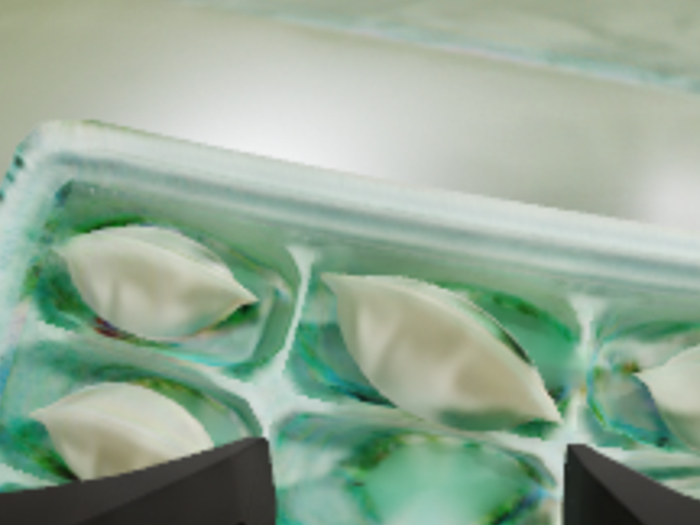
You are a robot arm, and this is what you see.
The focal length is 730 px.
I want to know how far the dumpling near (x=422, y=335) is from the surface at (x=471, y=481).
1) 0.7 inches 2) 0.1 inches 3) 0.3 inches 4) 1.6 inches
4
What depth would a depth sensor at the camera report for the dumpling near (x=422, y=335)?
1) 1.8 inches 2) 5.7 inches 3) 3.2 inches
2
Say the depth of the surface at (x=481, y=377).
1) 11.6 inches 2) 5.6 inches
2
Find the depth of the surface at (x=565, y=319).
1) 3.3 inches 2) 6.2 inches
2
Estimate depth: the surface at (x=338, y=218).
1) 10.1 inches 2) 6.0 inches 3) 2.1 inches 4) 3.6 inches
2
